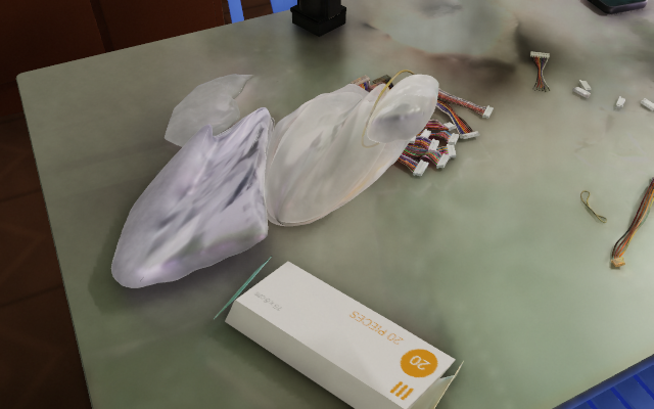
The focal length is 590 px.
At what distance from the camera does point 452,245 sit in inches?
24.13

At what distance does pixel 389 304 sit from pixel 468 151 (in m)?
0.248

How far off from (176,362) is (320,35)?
563 mm

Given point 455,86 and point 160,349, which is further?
point 455,86

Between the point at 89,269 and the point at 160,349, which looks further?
the point at 89,269

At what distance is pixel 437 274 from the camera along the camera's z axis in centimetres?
58.7

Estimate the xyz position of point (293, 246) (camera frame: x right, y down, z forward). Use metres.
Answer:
(-0.035, 0.044, 0.613)

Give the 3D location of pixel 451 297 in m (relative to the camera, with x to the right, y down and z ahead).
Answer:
(0.120, 0.089, 0.568)

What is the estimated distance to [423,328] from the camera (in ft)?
1.785

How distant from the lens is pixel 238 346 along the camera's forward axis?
532 millimetres

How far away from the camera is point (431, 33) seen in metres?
0.910

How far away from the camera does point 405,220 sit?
2.094 ft

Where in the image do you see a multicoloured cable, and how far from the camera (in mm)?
(619, 262), 590 mm

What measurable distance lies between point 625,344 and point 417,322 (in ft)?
0.615

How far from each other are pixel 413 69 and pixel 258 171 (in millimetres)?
345

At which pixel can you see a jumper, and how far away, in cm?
(444, 104), 77.3 cm

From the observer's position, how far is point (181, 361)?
20.53 inches

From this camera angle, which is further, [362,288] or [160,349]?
[362,288]

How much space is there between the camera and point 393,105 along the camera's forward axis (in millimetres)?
545
